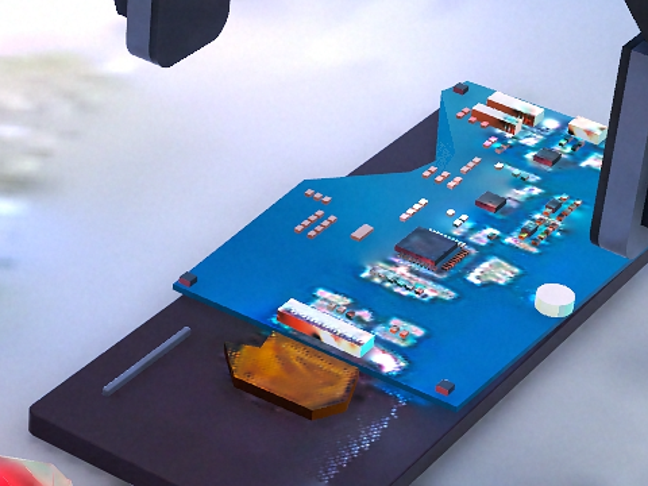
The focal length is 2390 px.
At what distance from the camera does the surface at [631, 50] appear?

Roughly 14.1 inches

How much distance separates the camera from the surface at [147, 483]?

Roughly 14.7 inches

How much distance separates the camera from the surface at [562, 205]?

Roughly 17.6 inches

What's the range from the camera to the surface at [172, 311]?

Roughly 16.1 inches

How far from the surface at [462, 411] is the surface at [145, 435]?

Roughly 2.1 inches

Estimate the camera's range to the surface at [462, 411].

Roughly 15.4 inches

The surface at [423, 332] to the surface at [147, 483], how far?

Roughly 2.4 inches

